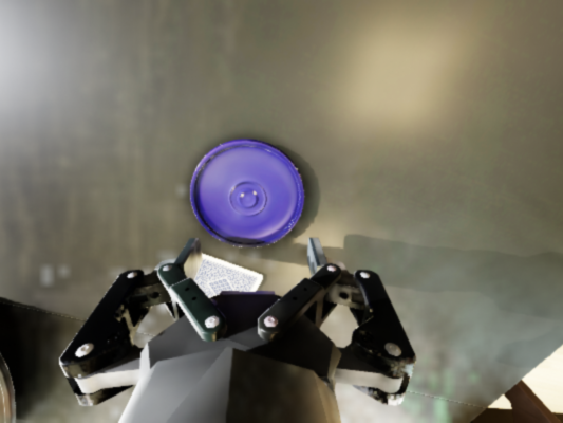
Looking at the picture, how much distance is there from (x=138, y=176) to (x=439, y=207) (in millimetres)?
243

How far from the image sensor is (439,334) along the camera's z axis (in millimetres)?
266

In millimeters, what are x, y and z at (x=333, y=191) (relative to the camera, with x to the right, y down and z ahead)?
(40, -16, 193)

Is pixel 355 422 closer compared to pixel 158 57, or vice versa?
pixel 158 57

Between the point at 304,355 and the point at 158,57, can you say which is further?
the point at 158,57

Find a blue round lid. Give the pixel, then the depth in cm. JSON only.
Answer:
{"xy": [268, 185], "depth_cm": 18.2}

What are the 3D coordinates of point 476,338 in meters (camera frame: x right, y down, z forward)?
(0.211, 0.138, 0.272)

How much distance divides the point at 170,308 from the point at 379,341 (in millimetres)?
116

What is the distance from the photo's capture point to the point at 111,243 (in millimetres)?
201

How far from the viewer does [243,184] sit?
181 mm

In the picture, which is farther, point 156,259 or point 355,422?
point 355,422

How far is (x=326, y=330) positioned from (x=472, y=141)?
0.21m

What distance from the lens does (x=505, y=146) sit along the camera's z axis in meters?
0.19

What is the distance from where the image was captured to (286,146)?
0.580 feet

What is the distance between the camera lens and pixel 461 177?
0.19m

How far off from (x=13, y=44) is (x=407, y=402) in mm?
510

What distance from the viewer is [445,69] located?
6.41 inches

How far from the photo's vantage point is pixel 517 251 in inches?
8.89
